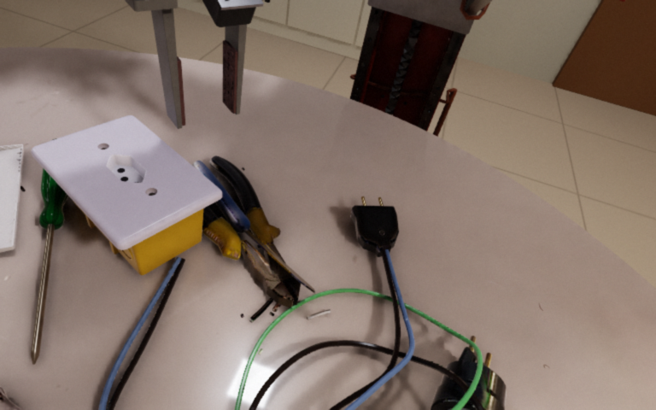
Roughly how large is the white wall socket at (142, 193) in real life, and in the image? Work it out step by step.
Physical size ≈ 12.0 cm
Endpoints: (84, 129), (190, 247)
Apparent size = √((190 − 84)² + (247 − 129)²) = 159 px
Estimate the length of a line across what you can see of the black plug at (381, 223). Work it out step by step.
Physical size ≈ 3.6 cm
Endpoints: (356, 231), (397, 219)
Apparent size = √((397 − 356)² + (231 − 219)²) = 43 px
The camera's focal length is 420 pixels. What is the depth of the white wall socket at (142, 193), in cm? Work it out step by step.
Distance from the camera = focal length × physical size ÷ apparent size = 420 × 12.0 ÷ 159 = 31.7 cm
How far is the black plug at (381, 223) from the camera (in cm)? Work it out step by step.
Distance from the camera = focal length × physical size ÷ apparent size = 420 × 3.6 ÷ 43 = 35.2 cm
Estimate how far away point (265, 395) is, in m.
0.27
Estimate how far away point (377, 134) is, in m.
0.50
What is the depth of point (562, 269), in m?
0.39
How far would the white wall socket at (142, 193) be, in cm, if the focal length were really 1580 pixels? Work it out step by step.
Distance from the camera = focal length × physical size ÷ apparent size = 1580 × 12.0 ÷ 159 = 119.2 cm
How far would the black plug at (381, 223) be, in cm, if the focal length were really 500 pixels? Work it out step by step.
Distance from the camera = focal length × physical size ÷ apparent size = 500 × 3.6 ÷ 43 = 41.9 cm
